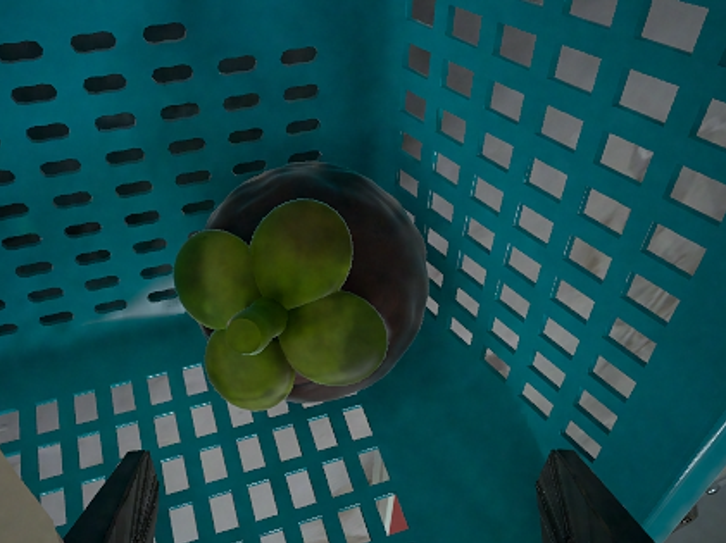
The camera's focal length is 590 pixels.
- the dark round fruit sideways correction (millimeters; count left as positive): 9
- the dark round fruit forward separation from the jaw tips along the tool axis (millimeters): 27
- required lateral move for the blue plastic basket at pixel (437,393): right
- gap fingertips pixel (52,416) (millimeters): 127
- remaining stroke from fingertips to the blue plastic basket (millimeters): 45
